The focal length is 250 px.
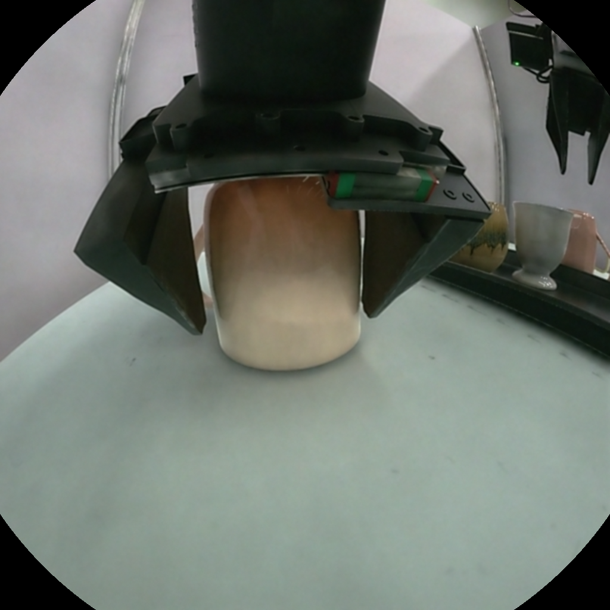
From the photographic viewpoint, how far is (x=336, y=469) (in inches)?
2.68

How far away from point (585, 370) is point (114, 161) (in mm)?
774

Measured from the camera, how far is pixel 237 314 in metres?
0.11

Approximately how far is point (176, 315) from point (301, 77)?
3.81 inches

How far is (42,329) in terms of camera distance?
170 millimetres

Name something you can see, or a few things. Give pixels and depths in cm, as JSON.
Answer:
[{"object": "grey mug", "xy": [540, 254], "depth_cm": 19.6}]

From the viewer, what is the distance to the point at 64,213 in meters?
0.27

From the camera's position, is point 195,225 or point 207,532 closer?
point 207,532

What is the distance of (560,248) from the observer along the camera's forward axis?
17.8cm

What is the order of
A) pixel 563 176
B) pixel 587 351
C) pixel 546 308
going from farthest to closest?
pixel 563 176
pixel 546 308
pixel 587 351

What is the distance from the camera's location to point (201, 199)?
517 millimetres

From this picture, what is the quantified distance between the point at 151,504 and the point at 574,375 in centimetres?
20.2

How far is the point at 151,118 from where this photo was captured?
0.08m

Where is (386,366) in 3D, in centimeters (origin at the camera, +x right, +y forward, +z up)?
(4.0, 11.9, -3.0)

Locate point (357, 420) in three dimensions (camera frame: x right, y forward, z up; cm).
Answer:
(2.0, 8.8, -4.3)

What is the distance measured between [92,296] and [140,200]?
32.4 cm

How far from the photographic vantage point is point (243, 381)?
0.11 m

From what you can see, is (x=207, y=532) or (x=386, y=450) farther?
(x=386, y=450)
